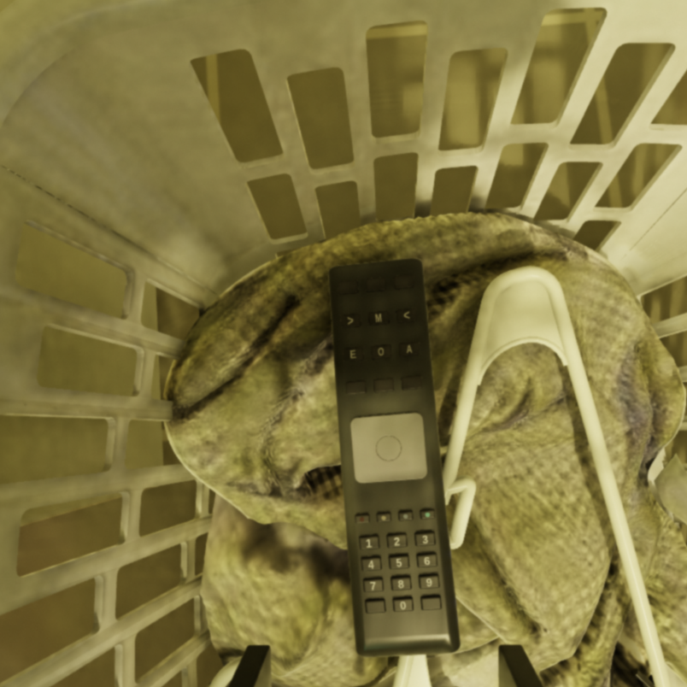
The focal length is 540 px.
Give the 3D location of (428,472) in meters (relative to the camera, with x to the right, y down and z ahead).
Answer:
(0.041, 0.062, 0.252)

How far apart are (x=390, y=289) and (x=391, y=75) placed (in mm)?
265

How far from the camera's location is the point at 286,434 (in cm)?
29.0

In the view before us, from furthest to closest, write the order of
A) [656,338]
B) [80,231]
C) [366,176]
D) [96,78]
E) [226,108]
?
[226,108] > [656,338] > [366,176] > [80,231] > [96,78]

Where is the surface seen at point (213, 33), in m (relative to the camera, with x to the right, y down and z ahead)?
(-0.045, -0.107, 0.193)

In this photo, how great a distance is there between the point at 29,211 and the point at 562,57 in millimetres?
415

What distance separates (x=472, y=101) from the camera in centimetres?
43.3

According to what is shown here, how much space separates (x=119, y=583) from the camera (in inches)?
15.58

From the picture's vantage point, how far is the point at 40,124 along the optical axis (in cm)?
19.7

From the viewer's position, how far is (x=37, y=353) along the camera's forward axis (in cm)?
20.3

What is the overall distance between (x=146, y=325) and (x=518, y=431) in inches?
10.63

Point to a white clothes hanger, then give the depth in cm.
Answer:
[507, 314], 27.0 cm

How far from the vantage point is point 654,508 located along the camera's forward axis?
1.075 ft

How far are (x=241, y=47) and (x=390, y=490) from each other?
19.4cm

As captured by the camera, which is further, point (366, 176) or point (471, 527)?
point (471, 527)

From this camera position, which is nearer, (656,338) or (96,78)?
(96,78)

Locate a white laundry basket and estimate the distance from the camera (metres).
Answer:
(120,121), 0.219 metres

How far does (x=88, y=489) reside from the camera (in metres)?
0.229

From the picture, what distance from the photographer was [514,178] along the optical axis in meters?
0.421
